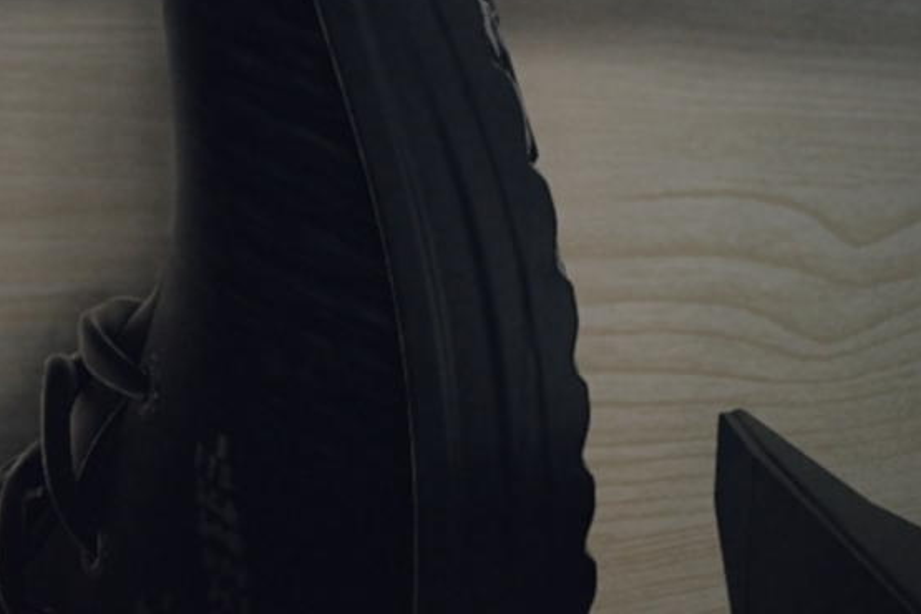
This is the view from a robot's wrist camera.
The left/right displacement of the point at (694, 442) relative to the tool tip is 3 in right.
The point at (870, 272) lies roughly 7 in from the fingertips.
The approach depth from the fingertips to the point at (694, 442) is about 5 in.
